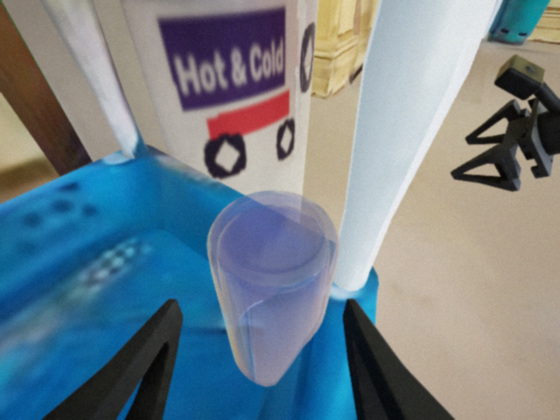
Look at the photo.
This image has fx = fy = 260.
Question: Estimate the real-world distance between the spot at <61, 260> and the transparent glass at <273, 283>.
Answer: 25.7 cm

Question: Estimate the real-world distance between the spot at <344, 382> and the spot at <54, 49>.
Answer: 47.5 cm

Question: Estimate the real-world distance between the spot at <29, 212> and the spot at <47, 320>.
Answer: 9.4 cm

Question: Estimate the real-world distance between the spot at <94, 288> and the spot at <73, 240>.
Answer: 5.2 cm

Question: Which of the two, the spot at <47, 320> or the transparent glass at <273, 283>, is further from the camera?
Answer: the spot at <47, 320>

